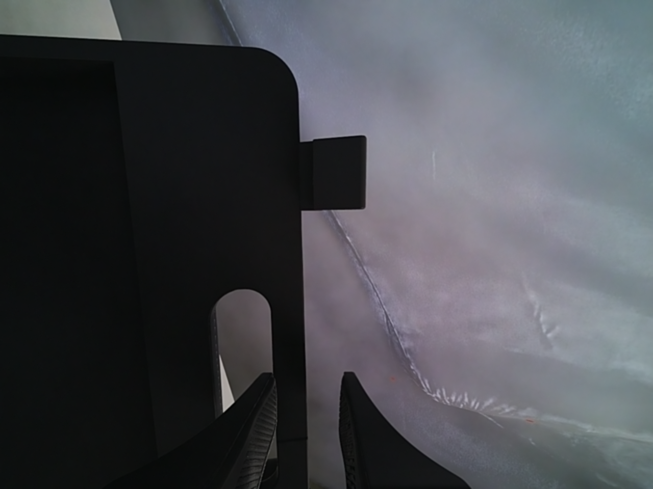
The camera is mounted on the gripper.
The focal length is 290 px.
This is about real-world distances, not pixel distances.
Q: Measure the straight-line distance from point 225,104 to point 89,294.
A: A string stretched from point 225,104 to point 89,294 would measure 10.2 centimeters.
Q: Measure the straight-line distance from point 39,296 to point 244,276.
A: A string stretched from point 39,296 to point 244,276 would measure 9.3 centimeters.
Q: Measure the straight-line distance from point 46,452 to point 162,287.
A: A string stretched from point 46,452 to point 162,287 would measure 10.8 centimeters.
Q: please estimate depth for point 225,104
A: The estimated depth of point 225,104 from the camera is 10.4 centimeters.
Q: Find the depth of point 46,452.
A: Point 46,452 appears at a camera distance of 13.5 centimeters.
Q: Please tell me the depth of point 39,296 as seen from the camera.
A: The distance between the camera and point 39,296 comes out to 12.5 centimeters.
